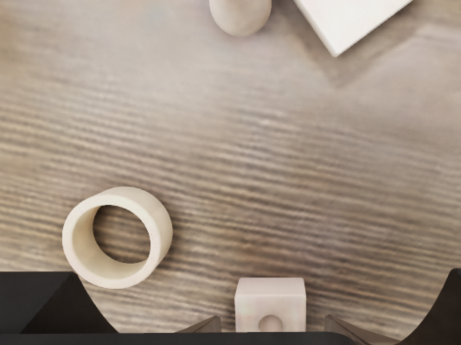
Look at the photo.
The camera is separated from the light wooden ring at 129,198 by 5.2 inches.
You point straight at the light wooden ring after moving 2.2 inches to the left and 2.4 inches up.
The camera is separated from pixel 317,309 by 6.2 inches.
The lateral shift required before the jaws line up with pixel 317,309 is 0.8 inches to the right.
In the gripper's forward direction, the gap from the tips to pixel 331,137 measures 1.1 inches.
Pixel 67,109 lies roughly 5.1 inches from the fingertips.
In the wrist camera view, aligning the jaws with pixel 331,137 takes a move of 1.0 inches to the right and 3.1 inches up.
